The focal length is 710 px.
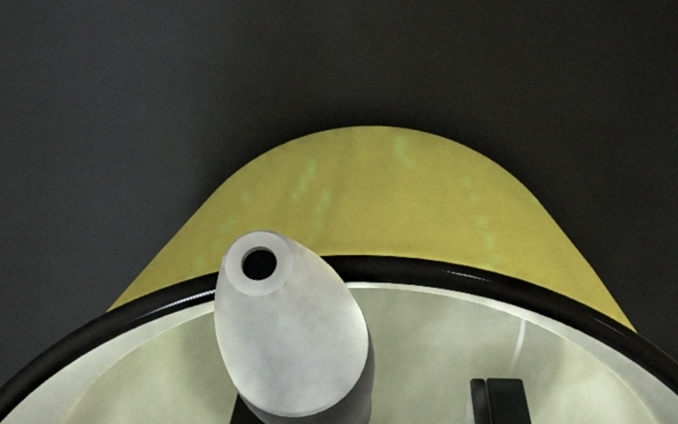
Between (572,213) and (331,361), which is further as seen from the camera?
(572,213)

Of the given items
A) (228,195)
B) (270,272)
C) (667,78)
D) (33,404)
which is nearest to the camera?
(270,272)

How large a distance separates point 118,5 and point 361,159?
0.212ft

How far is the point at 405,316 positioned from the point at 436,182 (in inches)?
2.33

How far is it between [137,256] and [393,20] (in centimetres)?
7.4

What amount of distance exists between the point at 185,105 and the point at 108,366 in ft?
0.265

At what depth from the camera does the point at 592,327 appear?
2.46 inches

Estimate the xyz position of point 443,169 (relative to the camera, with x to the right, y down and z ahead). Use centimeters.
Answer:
(1.6, -0.6, 10.7)

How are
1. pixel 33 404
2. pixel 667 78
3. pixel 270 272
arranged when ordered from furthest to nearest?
pixel 667 78, pixel 33 404, pixel 270 272

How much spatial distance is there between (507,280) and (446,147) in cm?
6.7

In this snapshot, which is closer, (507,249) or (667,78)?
(507,249)

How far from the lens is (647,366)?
6.4 centimetres

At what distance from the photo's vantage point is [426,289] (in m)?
0.065

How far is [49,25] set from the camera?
0.142 m

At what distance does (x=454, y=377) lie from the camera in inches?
6.15

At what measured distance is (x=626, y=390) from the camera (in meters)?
0.103

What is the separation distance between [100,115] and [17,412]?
8.9 cm

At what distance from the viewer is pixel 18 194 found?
0.154 meters

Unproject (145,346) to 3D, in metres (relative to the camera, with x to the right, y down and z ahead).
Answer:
(-0.033, 0.023, 0.125)

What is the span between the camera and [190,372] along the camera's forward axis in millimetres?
151

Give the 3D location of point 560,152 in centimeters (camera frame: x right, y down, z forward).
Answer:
(4.6, -1.2, 14.4)

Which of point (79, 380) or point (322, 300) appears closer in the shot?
point (322, 300)

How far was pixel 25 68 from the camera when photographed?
14.5 centimetres
